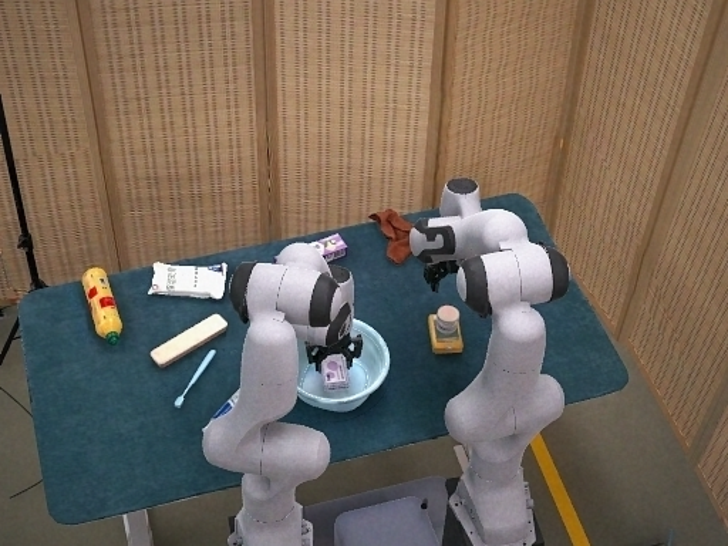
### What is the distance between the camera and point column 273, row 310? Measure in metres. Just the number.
2.47

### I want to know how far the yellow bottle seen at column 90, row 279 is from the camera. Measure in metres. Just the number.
3.29

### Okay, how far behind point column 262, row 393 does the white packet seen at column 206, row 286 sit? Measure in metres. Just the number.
0.86

